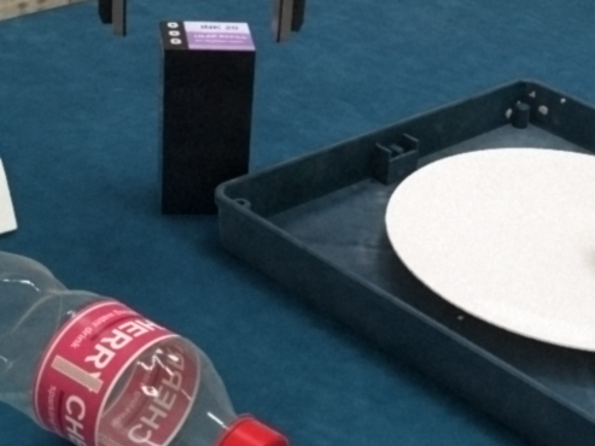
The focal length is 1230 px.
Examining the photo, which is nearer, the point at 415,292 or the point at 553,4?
the point at 415,292

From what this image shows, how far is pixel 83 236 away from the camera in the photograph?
2.178 feet

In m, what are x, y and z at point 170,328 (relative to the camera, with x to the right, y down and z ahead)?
(-0.061, 0.051, 0.597)

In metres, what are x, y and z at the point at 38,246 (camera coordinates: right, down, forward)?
(-0.136, 0.013, 0.652)

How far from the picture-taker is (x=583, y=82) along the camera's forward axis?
908mm

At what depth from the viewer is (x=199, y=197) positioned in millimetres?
686

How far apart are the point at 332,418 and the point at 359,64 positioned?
0.410 metres

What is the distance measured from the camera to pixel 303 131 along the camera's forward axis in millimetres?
797

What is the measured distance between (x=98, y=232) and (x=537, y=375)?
249mm

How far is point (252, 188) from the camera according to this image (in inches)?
26.39

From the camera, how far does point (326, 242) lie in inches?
26.35

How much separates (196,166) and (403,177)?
135 mm

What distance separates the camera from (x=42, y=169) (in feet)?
2.380

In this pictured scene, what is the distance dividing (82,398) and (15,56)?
1.444 feet

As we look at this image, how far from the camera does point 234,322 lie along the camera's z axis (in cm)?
60.5

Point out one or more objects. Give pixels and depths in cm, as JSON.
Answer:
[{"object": "clear plastic bottle", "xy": [123, 363], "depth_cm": 47.5}]
